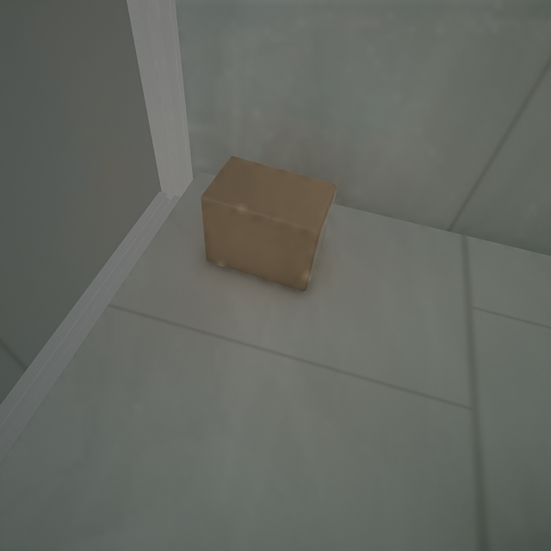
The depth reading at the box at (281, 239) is 36.7 cm.
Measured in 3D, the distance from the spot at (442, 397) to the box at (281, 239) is 20.7 cm.
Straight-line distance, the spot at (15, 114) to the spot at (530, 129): 48.1 cm.
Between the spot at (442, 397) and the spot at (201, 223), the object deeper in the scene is the spot at (201, 223).
